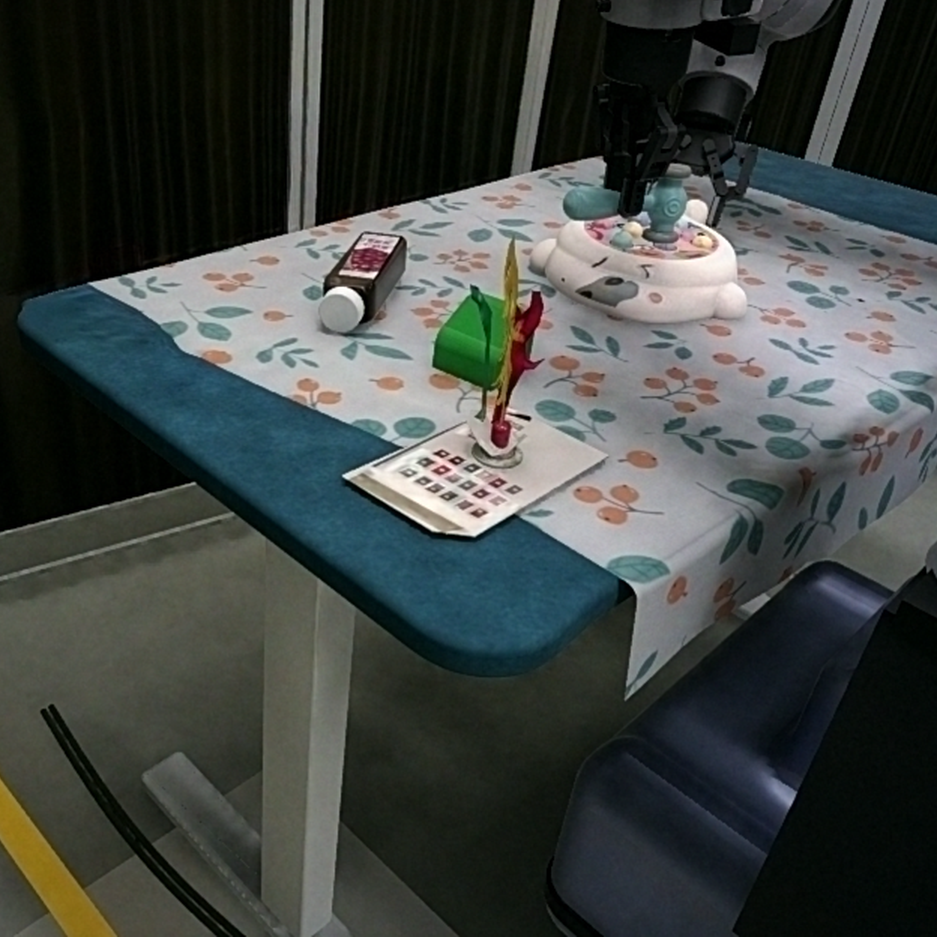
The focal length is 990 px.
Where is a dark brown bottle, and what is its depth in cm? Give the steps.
Pixel: (364, 271)
Opposite edges: (345, 252), (392, 289)
Size in the image = √((392 - 345)² + (289 - 252)²) = 60 px
Real size ≈ 6.1 cm
Depth = focal length · real size / size in the image = 990 · 6.1 / 60 = 100.7 cm
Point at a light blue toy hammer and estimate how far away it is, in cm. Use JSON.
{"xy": [668, 197], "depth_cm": 95.1}
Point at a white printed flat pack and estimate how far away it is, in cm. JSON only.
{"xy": [403, 478], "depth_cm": 73.9}
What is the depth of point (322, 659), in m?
0.929
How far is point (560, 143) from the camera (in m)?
1.892
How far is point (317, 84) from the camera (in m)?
1.487
